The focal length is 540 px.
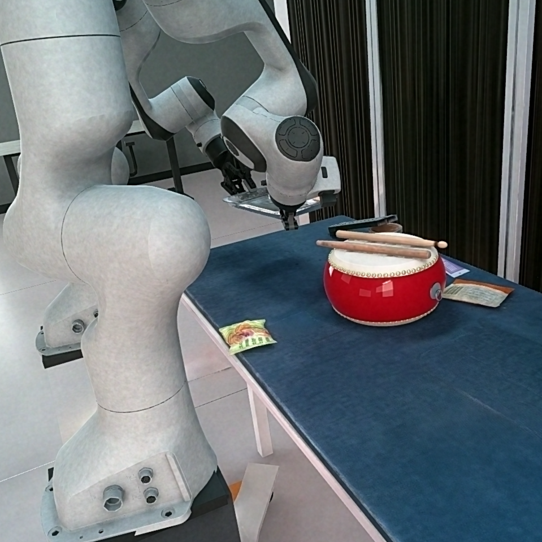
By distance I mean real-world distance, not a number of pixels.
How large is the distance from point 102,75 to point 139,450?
40.6cm

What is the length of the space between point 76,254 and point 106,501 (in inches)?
11.50

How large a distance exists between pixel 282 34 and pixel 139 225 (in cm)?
45.3

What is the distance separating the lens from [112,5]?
517mm

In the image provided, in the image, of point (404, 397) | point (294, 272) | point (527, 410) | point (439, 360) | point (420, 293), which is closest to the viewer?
point (527, 410)

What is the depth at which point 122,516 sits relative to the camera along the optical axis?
0.64 metres

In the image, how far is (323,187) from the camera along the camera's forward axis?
3.106ft

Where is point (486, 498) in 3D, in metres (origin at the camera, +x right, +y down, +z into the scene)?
(0.250, 0.264, 0.624)

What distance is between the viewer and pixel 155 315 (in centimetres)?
57.0

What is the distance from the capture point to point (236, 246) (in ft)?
5.12

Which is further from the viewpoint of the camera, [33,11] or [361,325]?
[361,325]

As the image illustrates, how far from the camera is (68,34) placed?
1.572 ft

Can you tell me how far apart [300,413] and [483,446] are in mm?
257

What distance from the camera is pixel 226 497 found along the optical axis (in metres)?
0.66

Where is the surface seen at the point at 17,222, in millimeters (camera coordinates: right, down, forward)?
(-267, -51, 576)

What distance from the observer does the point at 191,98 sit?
4.274 ft

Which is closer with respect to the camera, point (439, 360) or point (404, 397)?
point (404, 397)

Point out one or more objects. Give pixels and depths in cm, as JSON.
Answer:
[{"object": "black folding stand", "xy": [364, 222], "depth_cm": 135.3}, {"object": "red drum", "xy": [381, 276], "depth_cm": 97.0}, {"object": "drumstick", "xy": [418, 252], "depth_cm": 98.2}, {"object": "green snack bag", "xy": [247, 337], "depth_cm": 100.4}]
